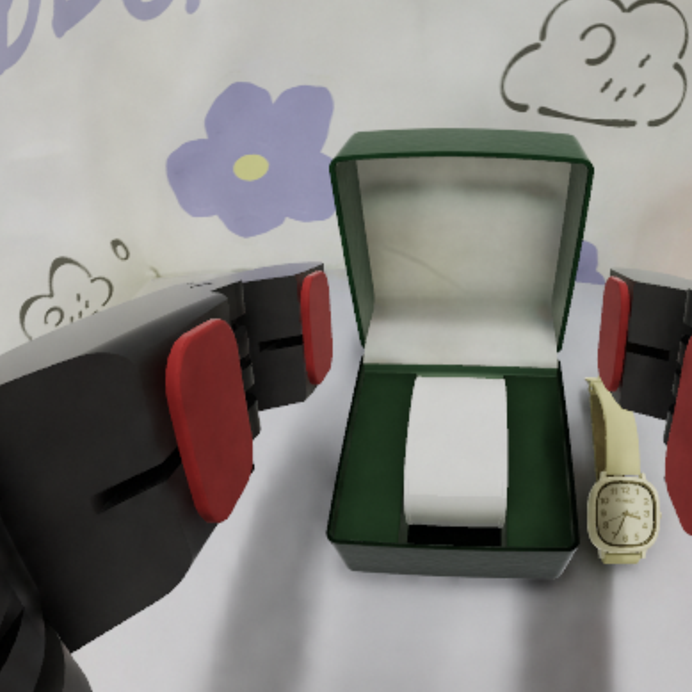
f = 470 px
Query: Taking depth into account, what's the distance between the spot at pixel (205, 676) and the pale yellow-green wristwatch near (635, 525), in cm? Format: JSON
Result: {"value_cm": 20.9}
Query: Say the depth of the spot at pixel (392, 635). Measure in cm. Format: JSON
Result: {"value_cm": 17.3}
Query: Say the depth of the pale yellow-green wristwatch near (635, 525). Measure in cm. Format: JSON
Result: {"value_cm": 16.4}
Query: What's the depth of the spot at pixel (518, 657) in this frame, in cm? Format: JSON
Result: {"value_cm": 15.3}
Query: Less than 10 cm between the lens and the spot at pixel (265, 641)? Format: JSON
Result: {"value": false}
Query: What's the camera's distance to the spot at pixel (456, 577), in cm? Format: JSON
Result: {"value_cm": 18.5}
